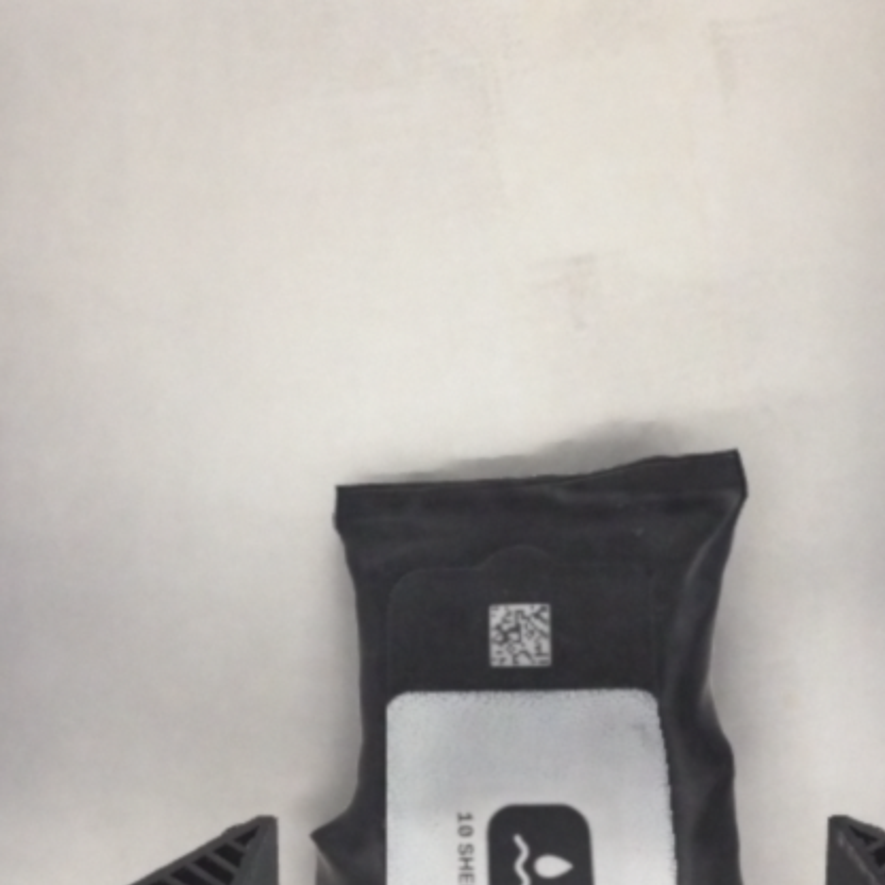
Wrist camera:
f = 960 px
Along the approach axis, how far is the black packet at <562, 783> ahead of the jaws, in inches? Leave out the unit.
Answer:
0.4
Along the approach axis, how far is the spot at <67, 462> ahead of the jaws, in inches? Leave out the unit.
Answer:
1.8
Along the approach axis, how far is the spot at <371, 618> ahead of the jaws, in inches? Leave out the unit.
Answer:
1.1
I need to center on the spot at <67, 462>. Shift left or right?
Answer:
left
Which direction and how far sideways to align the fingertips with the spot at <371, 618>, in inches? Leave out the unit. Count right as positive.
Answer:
-1.4
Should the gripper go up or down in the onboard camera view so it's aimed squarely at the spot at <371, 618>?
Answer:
up
